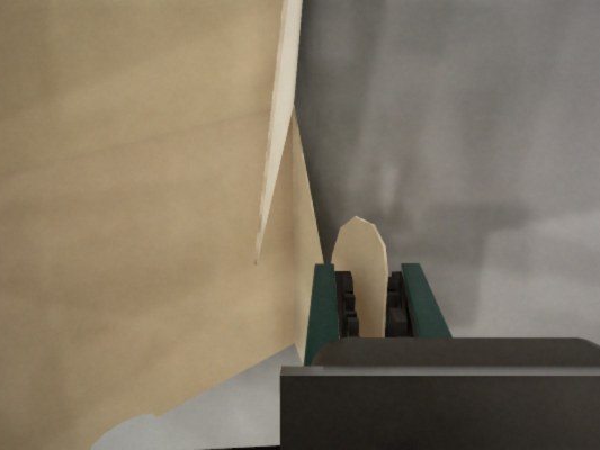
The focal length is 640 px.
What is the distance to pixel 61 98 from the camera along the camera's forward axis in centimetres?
12.8

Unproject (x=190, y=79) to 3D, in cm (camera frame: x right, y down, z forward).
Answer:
(-2.5, -3.3, 14.7)

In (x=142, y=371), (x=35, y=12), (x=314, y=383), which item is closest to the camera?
(x=314, y=383)

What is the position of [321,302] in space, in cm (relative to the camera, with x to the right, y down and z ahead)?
(0.4, 1.4, 11.9)

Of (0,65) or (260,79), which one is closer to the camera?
(0,65)

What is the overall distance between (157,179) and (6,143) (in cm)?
3.6

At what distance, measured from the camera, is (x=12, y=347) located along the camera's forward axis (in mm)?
142

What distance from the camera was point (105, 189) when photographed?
144mm

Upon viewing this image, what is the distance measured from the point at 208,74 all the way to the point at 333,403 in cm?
12.6

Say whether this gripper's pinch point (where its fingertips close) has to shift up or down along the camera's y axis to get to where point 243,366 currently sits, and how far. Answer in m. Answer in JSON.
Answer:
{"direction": "down", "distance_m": 0.024}

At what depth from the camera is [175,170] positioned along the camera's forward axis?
0.154 metres

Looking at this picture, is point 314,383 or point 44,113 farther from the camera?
point 44,113

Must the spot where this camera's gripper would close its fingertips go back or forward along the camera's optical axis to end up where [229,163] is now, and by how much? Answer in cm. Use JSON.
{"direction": "forward", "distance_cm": 2.7}

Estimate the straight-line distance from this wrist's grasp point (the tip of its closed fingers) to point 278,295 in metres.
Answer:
0.061

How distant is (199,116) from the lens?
0.153m

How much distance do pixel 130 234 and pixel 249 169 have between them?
0.036 m

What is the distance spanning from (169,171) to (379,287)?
6.2 centimetres

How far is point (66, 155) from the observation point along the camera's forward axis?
0.135 meters

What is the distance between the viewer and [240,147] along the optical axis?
0.542 ft

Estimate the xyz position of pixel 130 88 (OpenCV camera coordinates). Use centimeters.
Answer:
(-3.6, -2.9, 13.7)

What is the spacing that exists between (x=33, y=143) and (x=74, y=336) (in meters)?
0.049

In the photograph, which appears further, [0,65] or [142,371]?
[142,371]

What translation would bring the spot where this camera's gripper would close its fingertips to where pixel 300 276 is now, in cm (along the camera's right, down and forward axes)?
(-1.4, -0.4, 5.0)

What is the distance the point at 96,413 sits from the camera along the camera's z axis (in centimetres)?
16.4

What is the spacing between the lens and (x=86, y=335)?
153 millimetres

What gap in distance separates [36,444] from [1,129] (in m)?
0.078

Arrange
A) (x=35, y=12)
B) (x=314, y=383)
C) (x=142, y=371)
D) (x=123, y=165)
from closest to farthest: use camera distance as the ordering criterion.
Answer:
(x=314, y=383)
(x=35, y=12)
(x=123, y=165)
(x=142, y=371)
